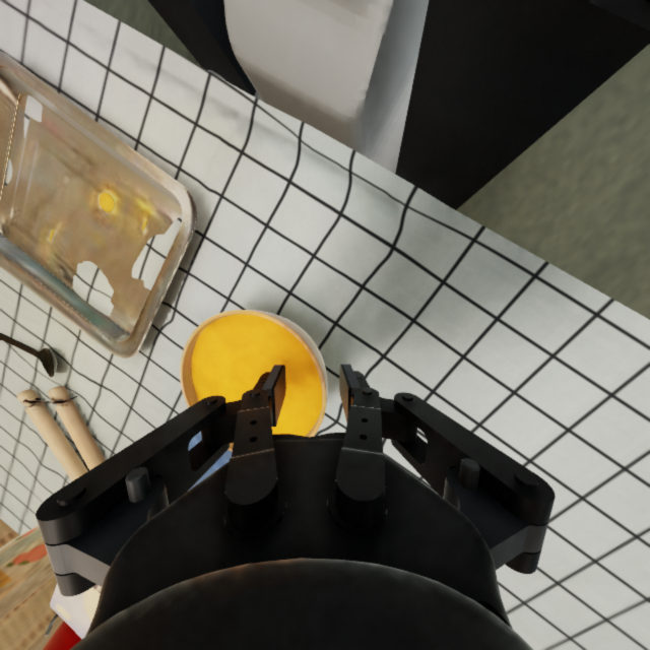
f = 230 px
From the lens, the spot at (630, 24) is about 13.0 cm away.
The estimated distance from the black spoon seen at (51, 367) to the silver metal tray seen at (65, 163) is 23.5 cm.
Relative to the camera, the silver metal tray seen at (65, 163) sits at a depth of 22.3 cm.
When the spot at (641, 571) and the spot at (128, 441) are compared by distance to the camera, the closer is the spot at (641, 571).
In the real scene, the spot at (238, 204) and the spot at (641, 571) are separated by 44.8 cm, point to point.
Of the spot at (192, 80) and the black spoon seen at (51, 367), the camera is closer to the spot at (192, 80).
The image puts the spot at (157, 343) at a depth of 24.3 cm.
